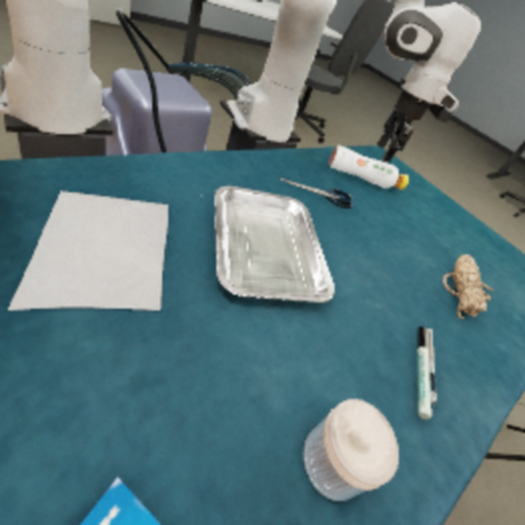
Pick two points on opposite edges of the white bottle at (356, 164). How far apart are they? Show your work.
Physical span: about 21.2 cm
Endpoints: (330, 155), (402, 181)
Span in pixels = sqrt((402 - 330)^2 + (181 - 155)^2) = 77 px
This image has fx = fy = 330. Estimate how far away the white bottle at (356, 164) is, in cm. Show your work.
Depth = focal length * physical span / span in pixels = 330 * 21.2 / 77 = 90.9 cm
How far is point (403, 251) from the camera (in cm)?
71.2
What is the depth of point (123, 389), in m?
0.339
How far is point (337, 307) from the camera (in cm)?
52.5
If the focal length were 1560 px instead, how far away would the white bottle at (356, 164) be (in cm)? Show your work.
Depth = focal length * physical span / span in pixels = 1560 * 21.2 / 77 = 429.5 cm
